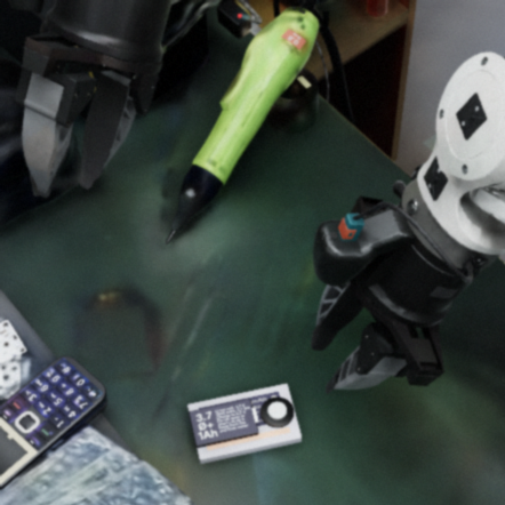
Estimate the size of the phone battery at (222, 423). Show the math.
Actual size: about 5.3 cm
Edges: (192, 430), (256, 416)
Size in the image = sqrt((256 - 192)^2 + (430 - 416)^2) = 66 px
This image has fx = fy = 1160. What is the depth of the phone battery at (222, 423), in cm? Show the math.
Distance from the camera = focal length * actual size / size in the image = 1160 * 5.3 / 66 = 93.2 cm
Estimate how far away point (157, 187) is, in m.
1.070
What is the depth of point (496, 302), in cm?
103.0
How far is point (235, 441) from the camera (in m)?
0.940
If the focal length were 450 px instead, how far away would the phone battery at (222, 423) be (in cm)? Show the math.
Distance from the camera = focal length * actual size / size in the image = 450 * 5.3 / 66 = 36.1 cm
